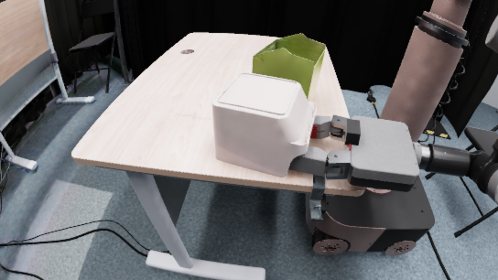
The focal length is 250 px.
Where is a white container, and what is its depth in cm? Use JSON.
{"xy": [267, 116], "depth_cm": 33.3}
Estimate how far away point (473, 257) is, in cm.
100.0
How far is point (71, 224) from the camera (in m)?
0.848
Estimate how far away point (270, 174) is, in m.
0.407
